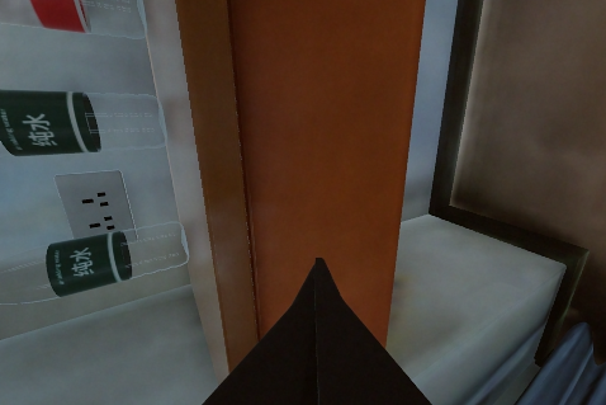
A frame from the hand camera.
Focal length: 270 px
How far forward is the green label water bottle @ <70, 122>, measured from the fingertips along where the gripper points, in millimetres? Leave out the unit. 181
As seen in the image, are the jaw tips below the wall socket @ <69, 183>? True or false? true
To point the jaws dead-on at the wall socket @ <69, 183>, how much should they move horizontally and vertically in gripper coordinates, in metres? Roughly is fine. 0.35 left; 0.08 down
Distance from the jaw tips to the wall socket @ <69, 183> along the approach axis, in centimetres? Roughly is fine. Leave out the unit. 25
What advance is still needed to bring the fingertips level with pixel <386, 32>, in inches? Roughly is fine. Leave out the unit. 5
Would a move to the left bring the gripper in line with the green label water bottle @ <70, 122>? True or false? true
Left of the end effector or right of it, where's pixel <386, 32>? right
